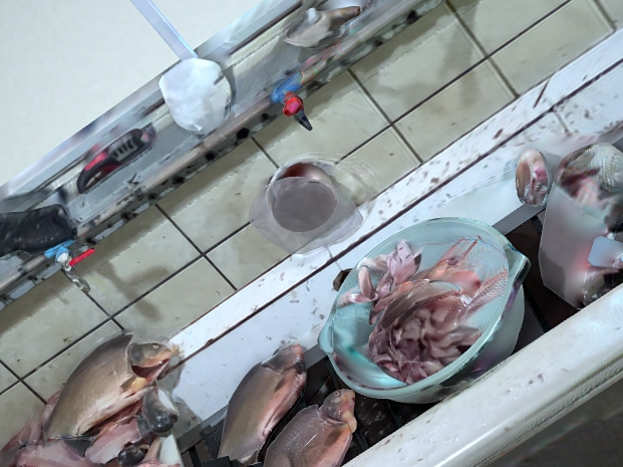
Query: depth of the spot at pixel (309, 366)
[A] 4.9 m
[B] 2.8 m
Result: A
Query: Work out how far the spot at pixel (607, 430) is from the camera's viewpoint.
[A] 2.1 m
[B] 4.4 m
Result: B
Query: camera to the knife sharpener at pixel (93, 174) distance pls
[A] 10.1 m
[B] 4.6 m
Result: B
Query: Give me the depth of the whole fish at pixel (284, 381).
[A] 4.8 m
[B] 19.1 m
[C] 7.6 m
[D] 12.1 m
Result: A
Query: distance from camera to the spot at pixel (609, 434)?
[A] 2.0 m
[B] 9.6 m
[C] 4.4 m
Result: C
